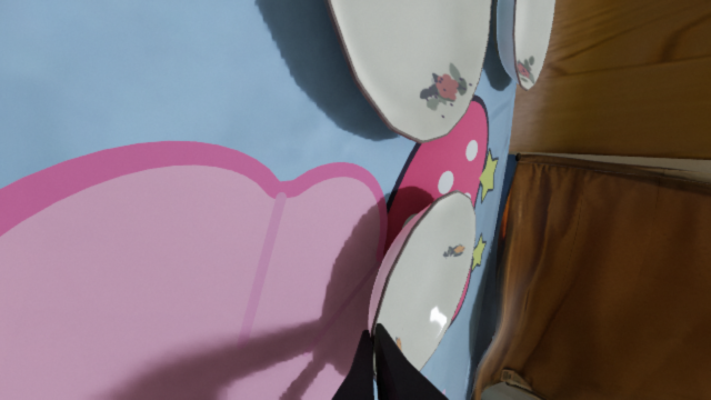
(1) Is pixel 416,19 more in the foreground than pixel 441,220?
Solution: yes
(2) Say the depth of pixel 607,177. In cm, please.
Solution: 27.7
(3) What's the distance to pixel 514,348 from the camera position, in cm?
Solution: 36.7
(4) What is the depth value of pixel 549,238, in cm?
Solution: 30.2
